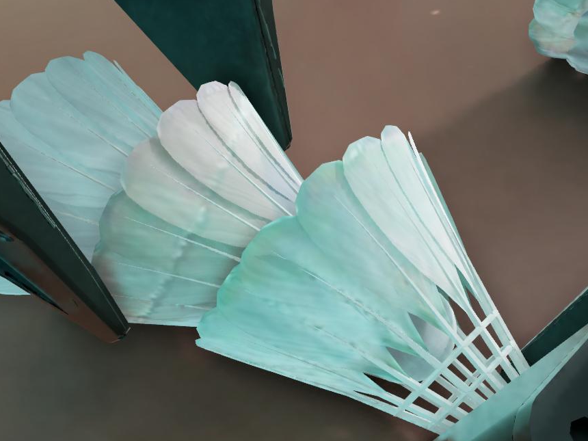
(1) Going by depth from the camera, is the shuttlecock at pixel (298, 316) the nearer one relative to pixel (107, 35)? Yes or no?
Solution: Yes
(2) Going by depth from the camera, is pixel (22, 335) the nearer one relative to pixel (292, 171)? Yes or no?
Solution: No
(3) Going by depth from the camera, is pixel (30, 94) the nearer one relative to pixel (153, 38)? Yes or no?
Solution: Yes
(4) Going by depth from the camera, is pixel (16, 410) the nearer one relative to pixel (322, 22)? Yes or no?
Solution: Yes
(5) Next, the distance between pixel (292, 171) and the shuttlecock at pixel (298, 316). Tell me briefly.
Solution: Close to 38 mm.
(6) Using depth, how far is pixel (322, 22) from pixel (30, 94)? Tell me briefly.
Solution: Roughly 159 mm in a straight line.
